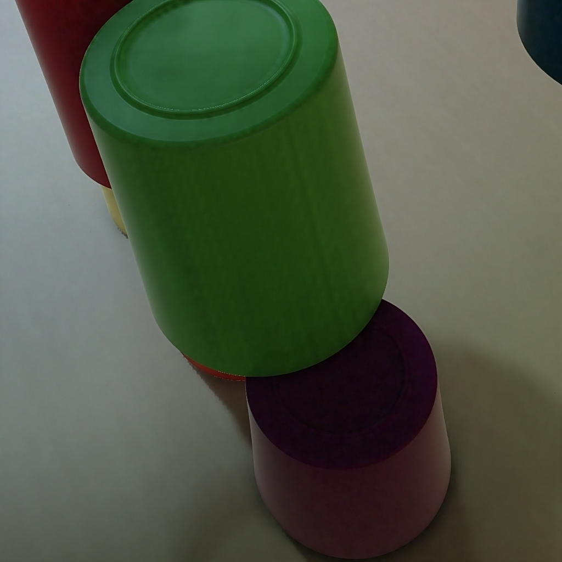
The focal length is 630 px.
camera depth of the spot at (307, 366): 17.5 cm
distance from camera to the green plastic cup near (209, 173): 11.8 cm
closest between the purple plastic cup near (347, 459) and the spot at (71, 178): the purple plastic cup near (347, 459)
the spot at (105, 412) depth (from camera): 26.7 cm
